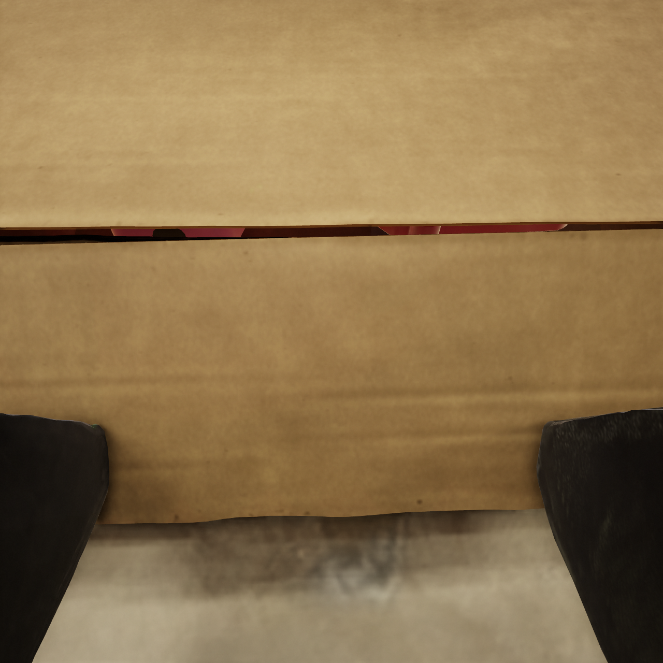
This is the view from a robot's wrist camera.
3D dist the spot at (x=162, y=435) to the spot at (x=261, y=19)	9.2 cm
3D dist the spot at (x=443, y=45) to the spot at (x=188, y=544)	11.7 cm
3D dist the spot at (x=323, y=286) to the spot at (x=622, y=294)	5.0 cm
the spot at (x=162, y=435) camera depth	11.2 cm
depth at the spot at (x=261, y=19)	14.1 cm
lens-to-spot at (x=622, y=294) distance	10.7 cm
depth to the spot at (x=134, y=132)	11.8 cm
